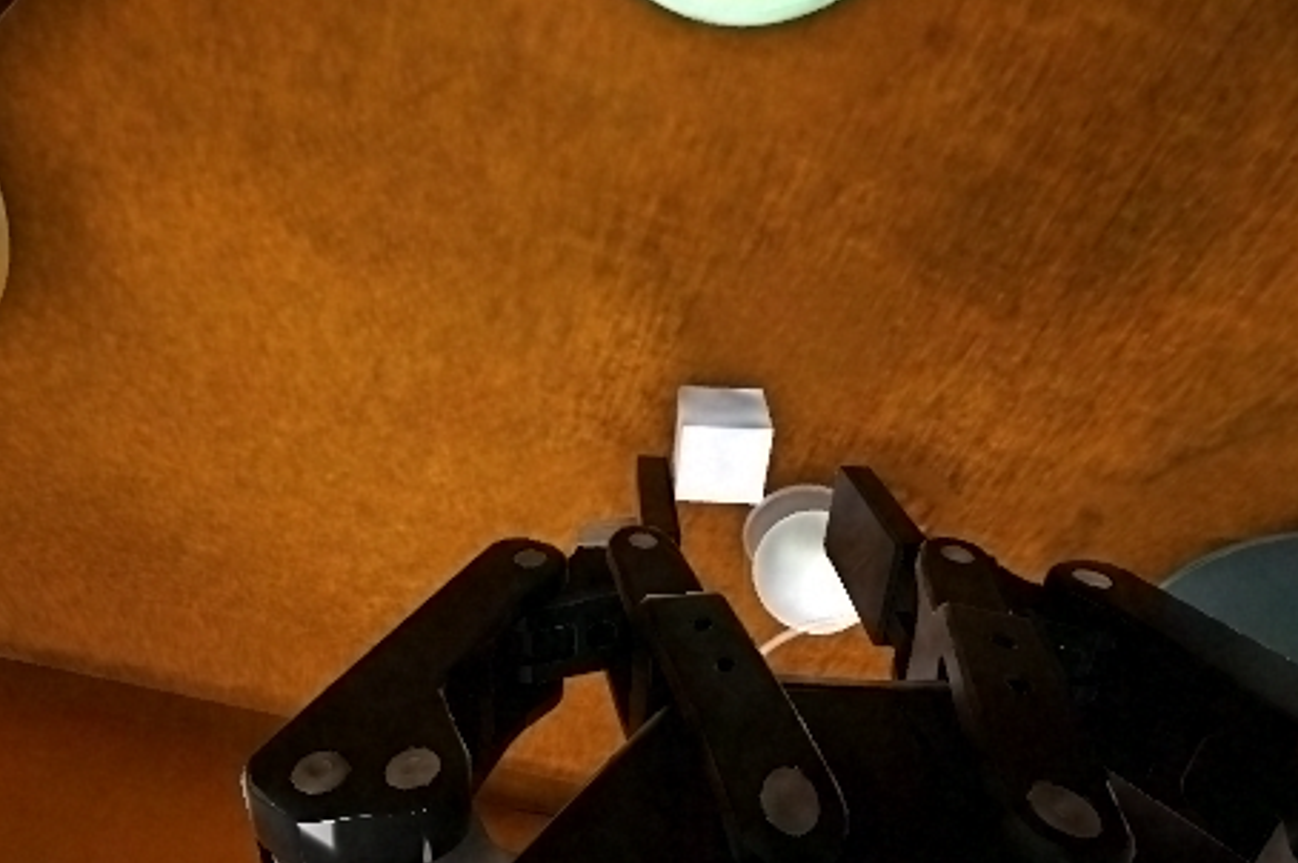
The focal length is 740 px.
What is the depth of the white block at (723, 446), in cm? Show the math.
Actual size ≈ 3.3 cm
Edges: (721, 502), (726, 389)
Apparent size = √((726 - 721)² + (502 - 389)²) = 113 px
Depth = focal length · actual size / apparent size = 740 · 3.3 / 113 = 21.6 cm
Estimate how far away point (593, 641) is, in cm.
12.3
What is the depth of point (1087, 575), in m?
0.115
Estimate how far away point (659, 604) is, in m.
0.097
